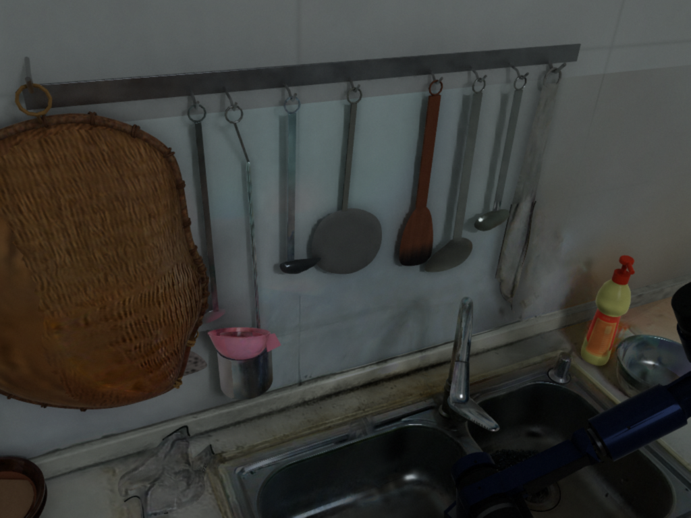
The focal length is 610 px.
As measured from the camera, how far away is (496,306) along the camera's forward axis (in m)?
1.338

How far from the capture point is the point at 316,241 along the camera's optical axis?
3.324 ft

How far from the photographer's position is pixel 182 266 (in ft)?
2.817

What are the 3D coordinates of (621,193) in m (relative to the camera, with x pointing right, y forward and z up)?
(0.598, 1.323, 0.141)

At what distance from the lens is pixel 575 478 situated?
126.7cm

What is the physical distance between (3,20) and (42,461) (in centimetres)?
69.7

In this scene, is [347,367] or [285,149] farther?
[347,367]

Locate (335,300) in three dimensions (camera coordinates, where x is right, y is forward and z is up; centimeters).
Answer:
(-1.8, 113.1, -7.7)

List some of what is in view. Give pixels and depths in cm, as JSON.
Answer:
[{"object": "wooden spatula", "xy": [418, 239], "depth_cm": 110.5}, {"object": "wicker basket", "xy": [133, 268], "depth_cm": 80.1}, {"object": "metal spatula", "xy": [459, 249], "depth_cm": 115.1}, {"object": "round metal skimmer", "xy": [342, 241], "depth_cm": 103.4}, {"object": "metallic soap pump", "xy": [563, 359], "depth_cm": 127.5}, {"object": "long hanging strip", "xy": [511, 266], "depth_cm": 126.0}]

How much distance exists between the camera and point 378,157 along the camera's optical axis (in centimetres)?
101.0

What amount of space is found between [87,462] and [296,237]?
53.2 cm

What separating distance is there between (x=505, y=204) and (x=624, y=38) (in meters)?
0.359

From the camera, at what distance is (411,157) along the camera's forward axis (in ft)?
3.404

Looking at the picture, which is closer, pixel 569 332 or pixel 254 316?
pixel 254 316

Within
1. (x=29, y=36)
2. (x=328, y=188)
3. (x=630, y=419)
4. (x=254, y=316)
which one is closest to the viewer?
(x=29, y=36)

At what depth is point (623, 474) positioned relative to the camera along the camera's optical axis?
1.199 meters

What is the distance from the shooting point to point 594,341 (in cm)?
131.8

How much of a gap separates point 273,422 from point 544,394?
1.918ft
